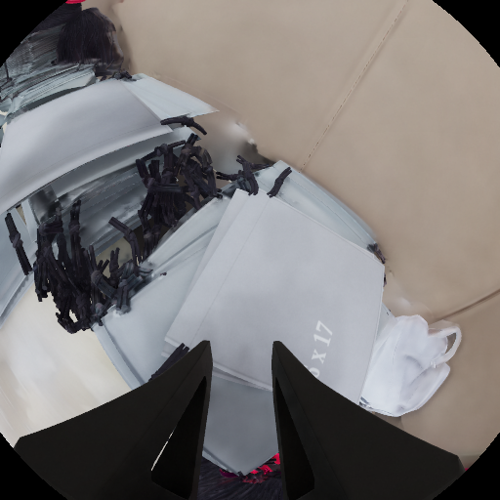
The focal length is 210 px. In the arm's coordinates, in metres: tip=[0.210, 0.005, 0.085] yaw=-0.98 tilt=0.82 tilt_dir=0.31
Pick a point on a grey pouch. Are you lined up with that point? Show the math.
Grey pouch: pixel (85, 114)
Going straight down, the gripper lands at: (220, 351)
Gap right in the image ≈ -0.157 m
Gap up in the image ≈ 0.173 m
Image right, in the arm's axes = (cos(yaw), sin(yaw)) = (cos(-0.98), sin(-0.98)) = (0.557, -0.830)
Image up, in the arm's axes = (-sin(yaw), cos(yaw)) = (0.830, 0.557)
Move = gap right × image right + gap up × image up = -0.157 × (0.557, -0.830) + 0.173 × (0.830, 0.557) = (0.056, 0.227) m
Goal = tip + move = (0.210, 0.005) + (0.056, 0.227) = (0.266, 0.232) m
Distance to move = √(0.056² + 0.227²) = 0.234 m
Lined up (within 0.02 m)? 0.234 ≥ 0.02, so no
